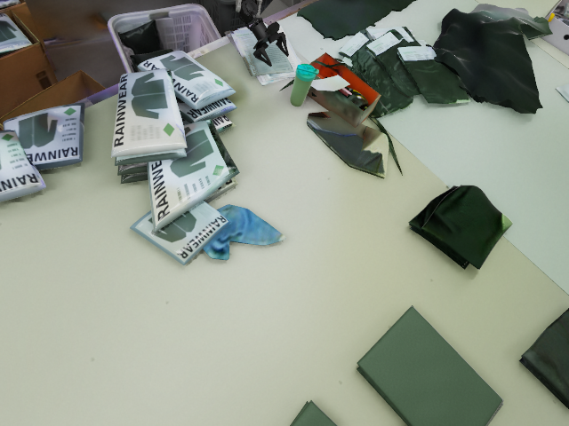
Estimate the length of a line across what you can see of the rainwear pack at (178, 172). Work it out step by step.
Actual size ≈ 30.1 cm
Opposite edges: (149, 192), (223, 143)
Size in pixels = √((223 − 149)² + (192 − 143)²) = 89 px
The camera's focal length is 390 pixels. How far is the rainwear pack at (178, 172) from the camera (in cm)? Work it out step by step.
Depth = focal length × actual size / size in pixels = 390 × 30.1 / 89 = 131.9 cm
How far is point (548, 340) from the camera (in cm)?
129.2
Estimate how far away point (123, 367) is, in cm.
107.4
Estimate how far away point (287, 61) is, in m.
1.701
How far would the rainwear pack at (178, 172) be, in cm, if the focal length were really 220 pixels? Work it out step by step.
Depth = focal length × actual size / size in pixels = 220 × 30.1 / 89 = 74.4 cm
